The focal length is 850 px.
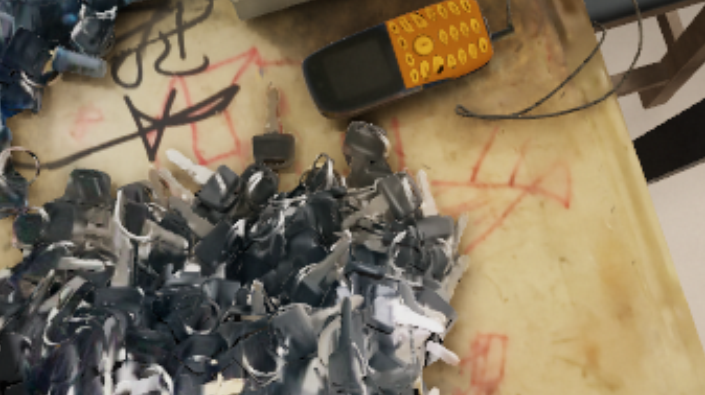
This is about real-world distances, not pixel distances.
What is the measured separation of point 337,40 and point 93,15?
0.156m

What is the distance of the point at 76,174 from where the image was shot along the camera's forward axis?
21.05 inches

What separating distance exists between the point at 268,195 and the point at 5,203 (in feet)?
0.538

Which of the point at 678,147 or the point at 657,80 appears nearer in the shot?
the point at 678,147

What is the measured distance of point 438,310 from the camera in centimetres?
51.9

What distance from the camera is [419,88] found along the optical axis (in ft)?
1.750

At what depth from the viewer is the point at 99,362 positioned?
0.471 meters

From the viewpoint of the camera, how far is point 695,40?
114.5cm

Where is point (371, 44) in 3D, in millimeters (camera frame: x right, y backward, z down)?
(12, -535, -96)

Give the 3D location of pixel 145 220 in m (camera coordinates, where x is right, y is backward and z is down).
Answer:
(-0.125, -0.521, 0.014)

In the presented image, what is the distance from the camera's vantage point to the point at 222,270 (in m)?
0.509

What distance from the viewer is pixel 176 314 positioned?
0.477 meters

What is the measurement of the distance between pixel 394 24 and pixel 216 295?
201 mm

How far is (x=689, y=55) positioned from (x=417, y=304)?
33.39 inches

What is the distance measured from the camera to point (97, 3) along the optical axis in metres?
0.545

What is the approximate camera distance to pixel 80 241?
529mm

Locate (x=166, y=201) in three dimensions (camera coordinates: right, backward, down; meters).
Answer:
(-0.116, -0.539, 0.003)

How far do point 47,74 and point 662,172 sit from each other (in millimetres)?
674

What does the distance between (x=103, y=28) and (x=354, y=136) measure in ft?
0.572
